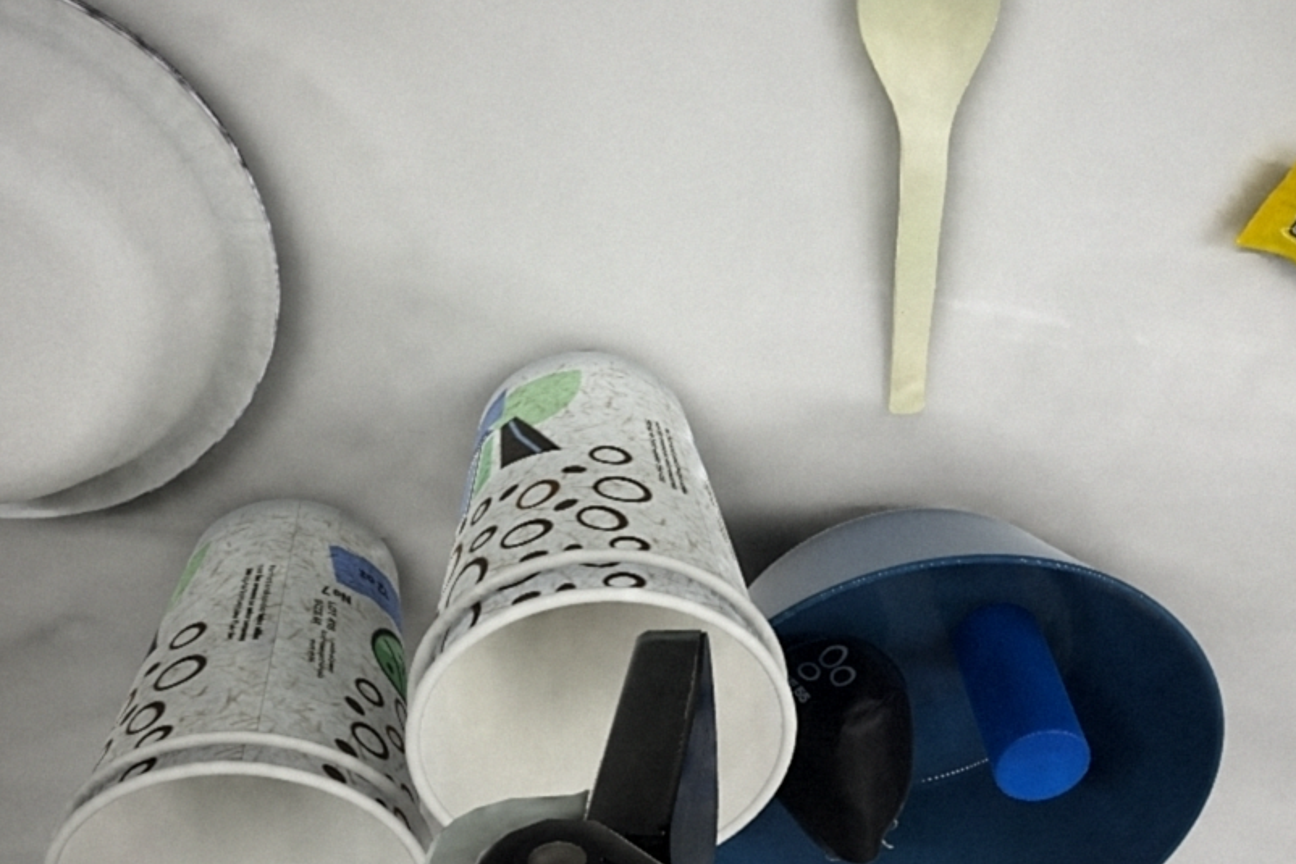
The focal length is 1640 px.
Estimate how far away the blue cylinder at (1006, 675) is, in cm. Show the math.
Real size ≈ 6.7 cm
Endpoints: (979, 607), (1054, 795)
Size in the image = √((1054 − 979)² + (795 − 607)²) = 202 px
Depth = focal length × real size / size in the image = 1640 × 6.7 / 202 = 54.4 cm
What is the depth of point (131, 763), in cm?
37.3
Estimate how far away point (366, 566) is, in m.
0.464
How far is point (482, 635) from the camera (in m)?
0.349
